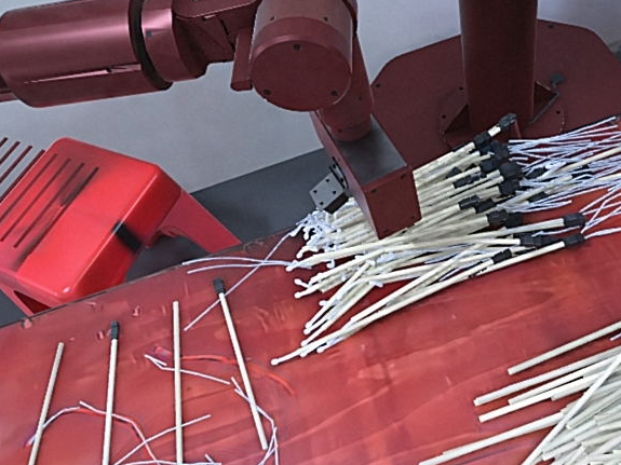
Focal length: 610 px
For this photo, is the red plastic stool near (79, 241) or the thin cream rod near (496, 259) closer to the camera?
thin cream rod
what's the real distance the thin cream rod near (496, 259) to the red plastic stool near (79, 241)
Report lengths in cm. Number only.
72.6
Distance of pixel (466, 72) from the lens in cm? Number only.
111.3
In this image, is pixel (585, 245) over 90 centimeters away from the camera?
no
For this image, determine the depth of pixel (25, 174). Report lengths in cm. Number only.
118.4
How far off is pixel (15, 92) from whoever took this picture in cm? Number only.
40.3
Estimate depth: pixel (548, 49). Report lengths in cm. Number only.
130.3
